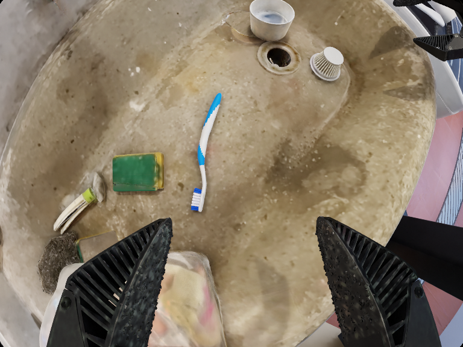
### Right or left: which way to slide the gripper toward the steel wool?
left

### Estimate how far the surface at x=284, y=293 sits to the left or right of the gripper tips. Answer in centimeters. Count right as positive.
6.0

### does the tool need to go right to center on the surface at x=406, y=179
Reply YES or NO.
YES.

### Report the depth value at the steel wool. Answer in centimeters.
25.3

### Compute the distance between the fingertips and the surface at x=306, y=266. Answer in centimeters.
17.3

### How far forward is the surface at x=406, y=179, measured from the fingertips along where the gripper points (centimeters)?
7.0

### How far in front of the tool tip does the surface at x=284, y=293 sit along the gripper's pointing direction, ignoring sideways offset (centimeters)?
1.2

